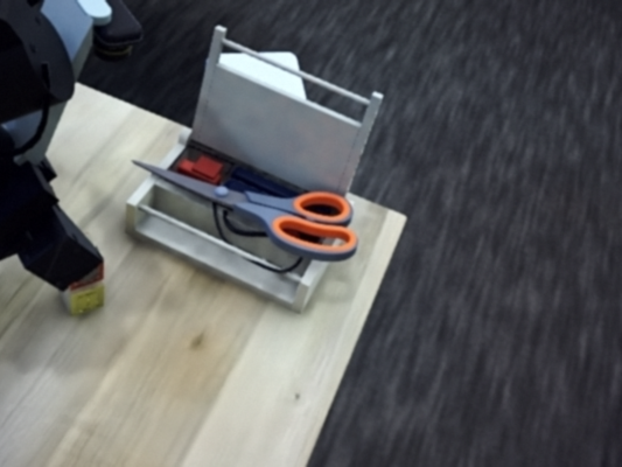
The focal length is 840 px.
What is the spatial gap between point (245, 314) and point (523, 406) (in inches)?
47.15

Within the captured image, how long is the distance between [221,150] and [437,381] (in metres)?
1.12

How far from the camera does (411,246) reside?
2036 mm

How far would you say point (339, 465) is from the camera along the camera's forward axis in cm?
160.9

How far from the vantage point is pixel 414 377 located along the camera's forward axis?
178.1 centimetres

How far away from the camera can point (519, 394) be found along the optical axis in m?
1.81

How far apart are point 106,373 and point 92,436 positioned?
5.7cm

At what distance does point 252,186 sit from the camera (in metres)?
0.80

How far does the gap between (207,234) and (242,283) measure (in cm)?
6.2

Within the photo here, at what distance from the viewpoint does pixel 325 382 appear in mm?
715

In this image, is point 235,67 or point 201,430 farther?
point 235,67

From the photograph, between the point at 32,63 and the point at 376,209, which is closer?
the point at 32,63

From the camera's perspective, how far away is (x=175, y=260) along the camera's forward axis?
0.77 metres

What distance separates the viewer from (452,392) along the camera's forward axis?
1774 mm

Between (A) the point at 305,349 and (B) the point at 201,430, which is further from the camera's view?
(A) the point at 305,349

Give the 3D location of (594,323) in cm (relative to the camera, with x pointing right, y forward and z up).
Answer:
(67.3, 198.8, -21.5)

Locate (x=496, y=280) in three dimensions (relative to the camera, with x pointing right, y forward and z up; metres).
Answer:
(0.447, 2.017, -0.114)
